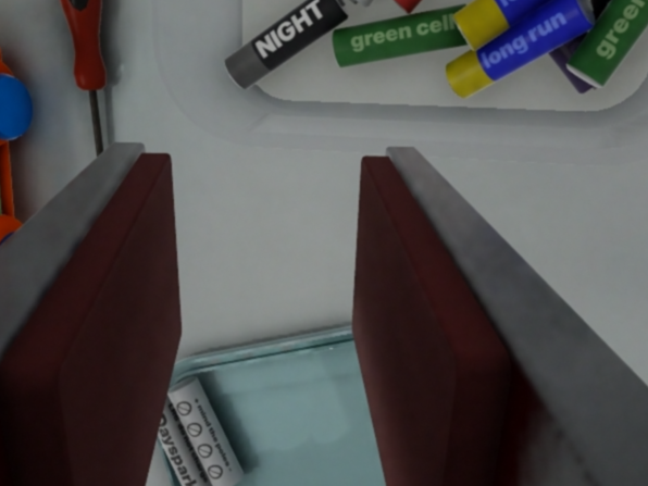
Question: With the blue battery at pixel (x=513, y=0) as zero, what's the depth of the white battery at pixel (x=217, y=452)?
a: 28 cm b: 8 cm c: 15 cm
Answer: b

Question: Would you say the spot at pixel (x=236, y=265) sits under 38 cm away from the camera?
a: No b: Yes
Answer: b

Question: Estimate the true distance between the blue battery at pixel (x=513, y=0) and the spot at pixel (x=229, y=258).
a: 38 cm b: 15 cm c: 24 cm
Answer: b

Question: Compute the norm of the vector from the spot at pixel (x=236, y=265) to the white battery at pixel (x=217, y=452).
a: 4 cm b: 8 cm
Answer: b

